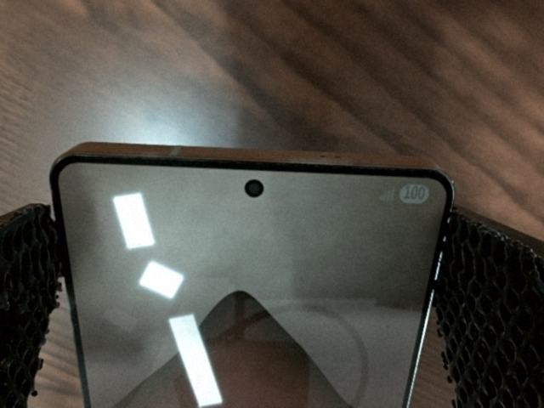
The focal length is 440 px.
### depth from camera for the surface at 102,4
16.3 cm

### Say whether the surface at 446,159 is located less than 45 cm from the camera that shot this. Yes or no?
Yes

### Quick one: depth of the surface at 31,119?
18.1 cm

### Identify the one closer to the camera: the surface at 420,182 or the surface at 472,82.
The surface at 420,182

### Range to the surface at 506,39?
16.6 cm

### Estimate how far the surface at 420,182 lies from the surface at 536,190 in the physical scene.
13.8 cm

